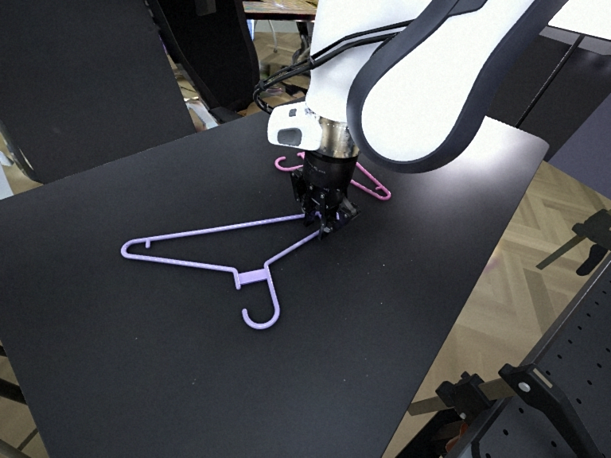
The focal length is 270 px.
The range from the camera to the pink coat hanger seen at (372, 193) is 602 mm.
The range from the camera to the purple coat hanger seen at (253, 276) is 429 mm.
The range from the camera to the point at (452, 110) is 178 mm.
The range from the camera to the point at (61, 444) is 279 mm.
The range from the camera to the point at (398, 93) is 182 mm.
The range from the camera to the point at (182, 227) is 487 mm.
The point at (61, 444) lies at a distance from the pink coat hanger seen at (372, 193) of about 594 mm.
